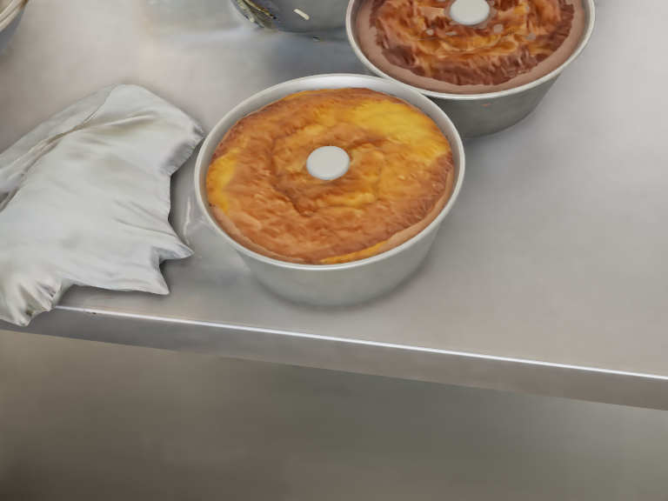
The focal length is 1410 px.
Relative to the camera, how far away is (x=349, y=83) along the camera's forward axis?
42.79 inches

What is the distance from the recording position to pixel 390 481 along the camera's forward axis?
1.65 m

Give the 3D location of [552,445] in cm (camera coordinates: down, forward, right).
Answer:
(23.0, 166.2, 25.8)

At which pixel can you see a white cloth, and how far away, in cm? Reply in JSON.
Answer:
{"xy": [112, 147], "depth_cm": 111.5}

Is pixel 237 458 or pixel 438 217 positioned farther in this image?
pixel 237 458

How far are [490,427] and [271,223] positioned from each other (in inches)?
30.27

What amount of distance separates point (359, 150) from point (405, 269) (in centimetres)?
9.3

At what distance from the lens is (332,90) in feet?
3.55

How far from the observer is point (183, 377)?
177.5 cm

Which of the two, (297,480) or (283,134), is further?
(297,480)

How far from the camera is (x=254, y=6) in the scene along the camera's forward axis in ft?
3.99

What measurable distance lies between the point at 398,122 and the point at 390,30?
10.4 centimetres

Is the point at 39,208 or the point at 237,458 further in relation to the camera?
the point at 237,458

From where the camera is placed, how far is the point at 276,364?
1.77m

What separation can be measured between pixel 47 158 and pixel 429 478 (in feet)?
2.38

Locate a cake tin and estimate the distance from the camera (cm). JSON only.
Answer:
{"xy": [306, 283], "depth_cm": 99.4}

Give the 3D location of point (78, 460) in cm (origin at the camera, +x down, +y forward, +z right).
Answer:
(25.4, 170.6, -30.9)

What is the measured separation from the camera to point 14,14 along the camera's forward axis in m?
1.15

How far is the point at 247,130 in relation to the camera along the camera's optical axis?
3.462ft
